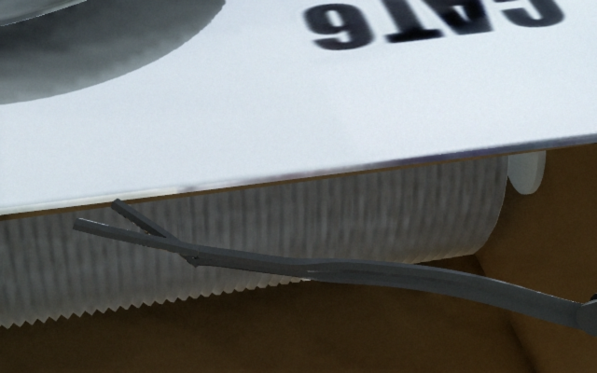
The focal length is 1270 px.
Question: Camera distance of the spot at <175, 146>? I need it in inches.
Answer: 15.5 inches.

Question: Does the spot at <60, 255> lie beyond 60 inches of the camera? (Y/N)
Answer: N.

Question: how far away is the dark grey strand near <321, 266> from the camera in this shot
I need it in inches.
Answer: 13.0 inches.

